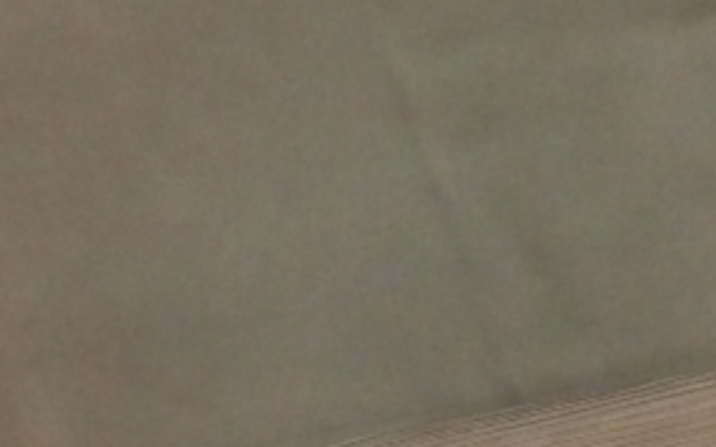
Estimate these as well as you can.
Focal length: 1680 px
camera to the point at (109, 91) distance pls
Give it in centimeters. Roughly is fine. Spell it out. sixty-nine centimetres
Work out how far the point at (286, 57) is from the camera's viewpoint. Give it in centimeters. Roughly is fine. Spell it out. sixty-six centimetres
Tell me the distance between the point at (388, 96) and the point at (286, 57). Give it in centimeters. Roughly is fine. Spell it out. four centimetres
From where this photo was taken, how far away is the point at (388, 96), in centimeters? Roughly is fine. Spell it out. sixty-five centimetres
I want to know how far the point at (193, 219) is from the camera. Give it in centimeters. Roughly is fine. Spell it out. seventy centimetres
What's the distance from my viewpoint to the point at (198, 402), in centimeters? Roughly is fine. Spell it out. seventy-four centimetres
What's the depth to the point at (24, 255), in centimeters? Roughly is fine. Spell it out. seventy-four centimetres
